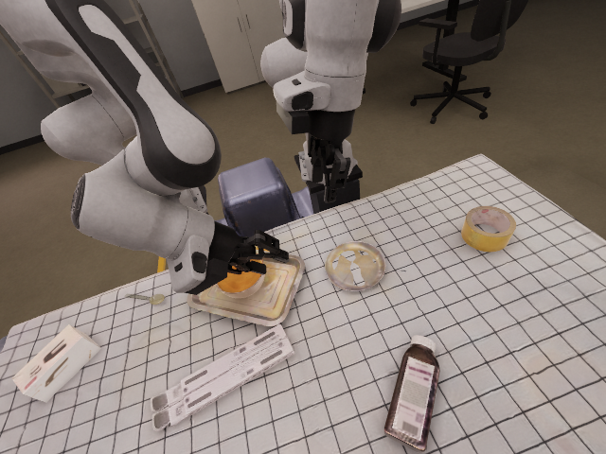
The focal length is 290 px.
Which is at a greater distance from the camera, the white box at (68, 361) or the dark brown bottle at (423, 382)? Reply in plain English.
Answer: My answer is the white box.
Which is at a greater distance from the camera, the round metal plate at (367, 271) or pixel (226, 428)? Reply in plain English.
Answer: My answer is the round metal plate at (367, 271).
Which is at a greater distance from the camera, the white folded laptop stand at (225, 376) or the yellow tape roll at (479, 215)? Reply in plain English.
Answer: My answer is the yellow tape roll.
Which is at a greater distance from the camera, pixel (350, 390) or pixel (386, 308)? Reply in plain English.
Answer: My answer is pixel (386, 308).
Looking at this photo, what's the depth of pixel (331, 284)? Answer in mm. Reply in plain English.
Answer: 659 millimeters.
